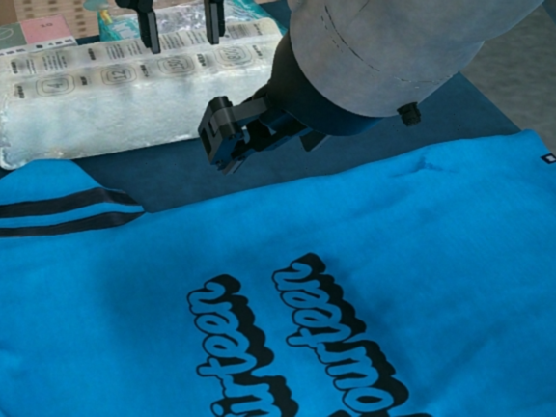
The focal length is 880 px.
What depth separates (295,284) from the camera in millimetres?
724

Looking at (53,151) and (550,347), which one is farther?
(53,151)

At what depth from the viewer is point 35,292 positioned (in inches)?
28.20

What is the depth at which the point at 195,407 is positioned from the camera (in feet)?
2.03

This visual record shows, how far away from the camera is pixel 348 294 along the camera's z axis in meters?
0.71

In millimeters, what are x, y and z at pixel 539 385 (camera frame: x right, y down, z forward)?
(187, 127, 636)

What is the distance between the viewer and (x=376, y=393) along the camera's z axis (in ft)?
2.09

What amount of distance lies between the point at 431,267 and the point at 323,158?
0.19 meters

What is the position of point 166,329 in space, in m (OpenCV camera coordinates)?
(-0.086, 0.094, 0.676)

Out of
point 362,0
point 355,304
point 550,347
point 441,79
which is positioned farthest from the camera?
point 355,304

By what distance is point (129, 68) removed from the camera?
86.1cm

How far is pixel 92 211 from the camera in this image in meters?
0.78

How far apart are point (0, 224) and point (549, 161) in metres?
0.52

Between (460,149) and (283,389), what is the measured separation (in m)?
0.31

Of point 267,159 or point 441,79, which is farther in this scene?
point 267,159

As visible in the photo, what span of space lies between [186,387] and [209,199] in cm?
21.2

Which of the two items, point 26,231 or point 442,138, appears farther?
point 442,138

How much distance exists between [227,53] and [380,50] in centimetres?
49.2

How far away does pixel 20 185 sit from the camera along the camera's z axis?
0.80 meters

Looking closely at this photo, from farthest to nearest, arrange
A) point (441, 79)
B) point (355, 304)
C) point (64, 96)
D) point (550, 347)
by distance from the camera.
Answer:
point (64, 96) → point (355, 304) → point (550, 347) → point (441, 79)

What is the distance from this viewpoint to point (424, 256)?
73.7 cm

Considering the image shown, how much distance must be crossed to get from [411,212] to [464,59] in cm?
37.0

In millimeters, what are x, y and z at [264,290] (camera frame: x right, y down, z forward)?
(-11, 67, 716)
